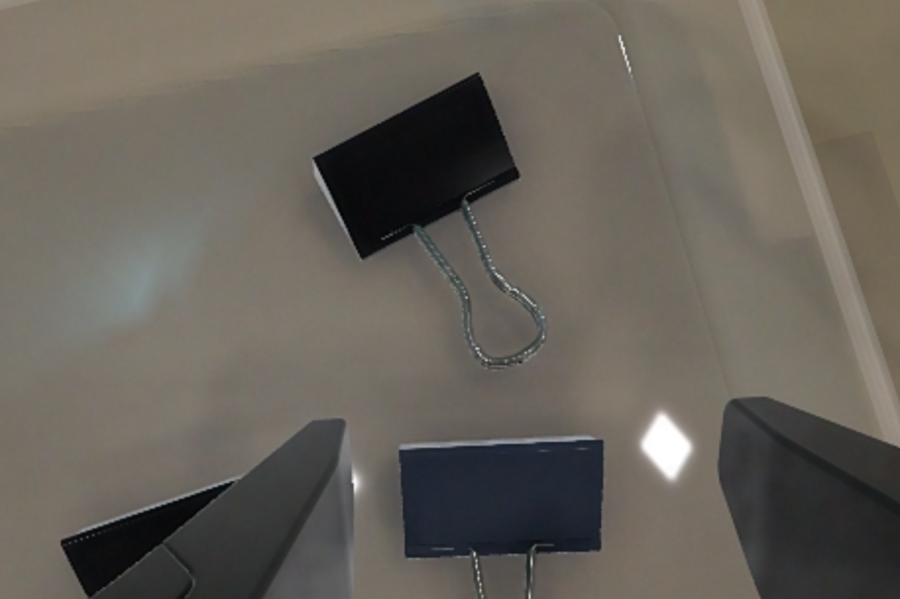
How far sideways must you move the gripper to be aligned with the large black binder clip seen at <445, 171>?

0.7 centimeters to the left

what in-plane offset gets the end effector aligned with the dark blue binder clip seen at <488, 490> in the wrist cam view

0.0 centimeters to the left / 2.6 centimeters down

In the camera on the hand, the large black binder clip seen at <445, 171> is how much up or down from the gripper center line?

1.6 centimeters up

How far must you still advance to be level with the dark blue binder clip seen at <488, 490>?

Around 3.3 centimeters

What's the along-axis gap between the gripper tips and the large black binder clip seen at <445, 171>?

Around 6.9 centimeters

